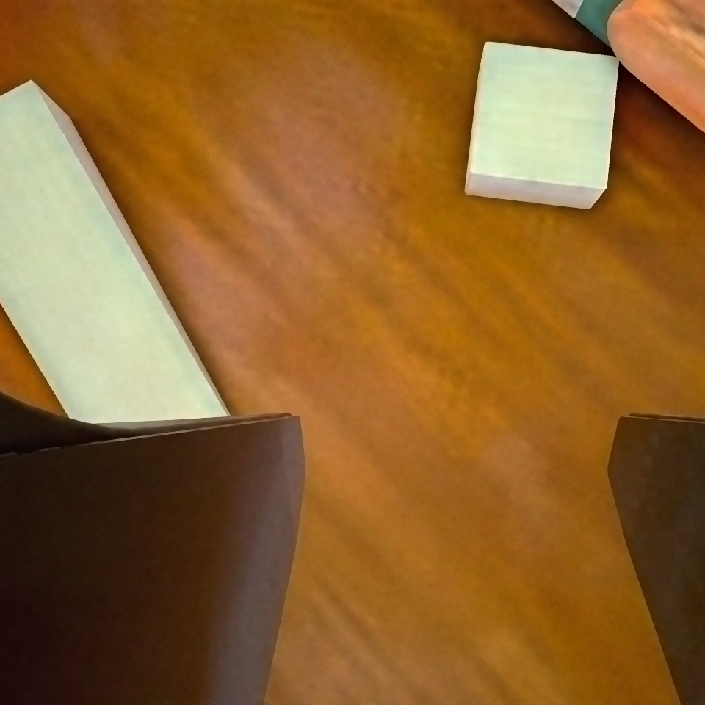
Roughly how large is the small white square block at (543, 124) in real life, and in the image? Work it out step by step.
Actual span ~ 3.2 cm
Edges: (534, 202), (552, 49)
Span in the image = sqrt((552 - 534)**2 + (202 - 49)**2) = 154 px
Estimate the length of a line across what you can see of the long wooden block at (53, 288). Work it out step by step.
Actual span ~ 3.0 cm
Edges: (6, 314), (137, 243)
Span in the image = sqrt((137 - 6)**2 + (314 - 243)**2) = 149 px
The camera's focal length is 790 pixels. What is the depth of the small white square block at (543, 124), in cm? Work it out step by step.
Depth = focal length * actual span / span in the image = 790 * 3.2 / 154 = 16.4 cm
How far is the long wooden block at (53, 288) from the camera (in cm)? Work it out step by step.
Depth = focal length * actual span / span in the image = 790 * 3.0 / 149 = 15.9 cm
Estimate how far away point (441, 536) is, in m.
0.170
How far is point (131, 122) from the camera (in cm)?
18.1
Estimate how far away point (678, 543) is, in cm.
8.9
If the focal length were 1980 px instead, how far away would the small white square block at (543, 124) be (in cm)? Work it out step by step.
Depth = focal length * actual span / span in the image = 1980 * 3.2 / 154 = 41.1 cm
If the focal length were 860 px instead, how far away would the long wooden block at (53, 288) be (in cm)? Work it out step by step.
Depth = focal length * actual span / span in the image = 860 * 3.0 / 149 = 17.3 cm
